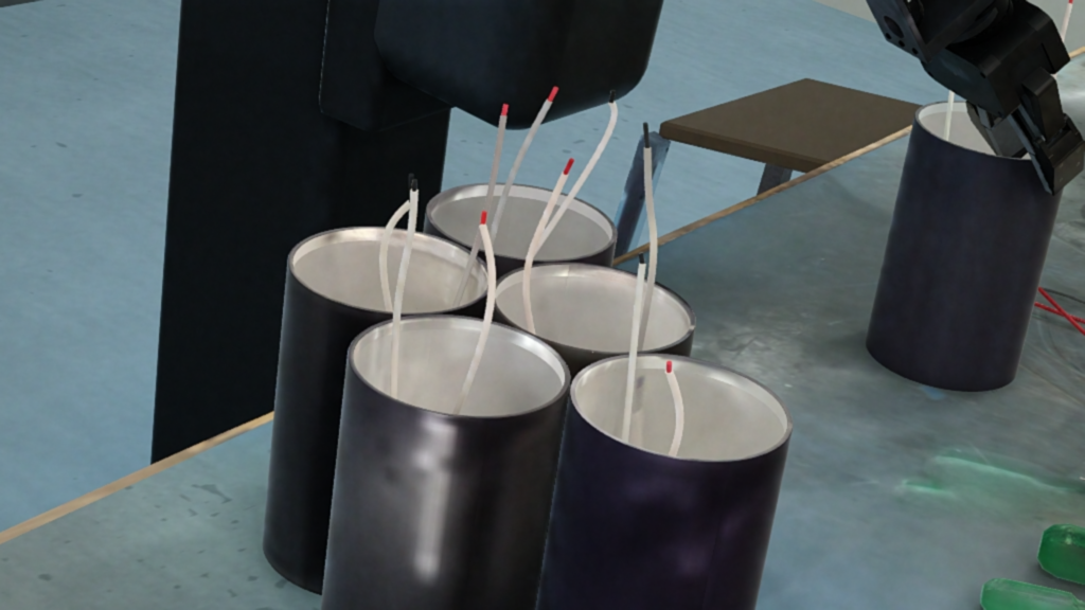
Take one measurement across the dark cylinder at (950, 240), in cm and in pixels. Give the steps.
True size ≈ 10.2 cm
Endpoints: (890, 227), (1044, 261)
Size in the image = √((1044 − 890)² + (261 − 227)²) = 158 px
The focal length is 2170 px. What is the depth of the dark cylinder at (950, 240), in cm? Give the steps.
Distance from the camera = focal length × true size ÷ size in the image = 2170 × 10.2 ÷ 158 = 140.1 cm
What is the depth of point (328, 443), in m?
1.08
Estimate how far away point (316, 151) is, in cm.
165.2
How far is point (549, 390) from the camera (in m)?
1.04
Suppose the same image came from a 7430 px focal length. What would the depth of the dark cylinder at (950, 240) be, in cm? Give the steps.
Distance from the camera = focal length × true size ÷ size in the image = 7430 × 10.2 ÷ 158 = 479.7 cm
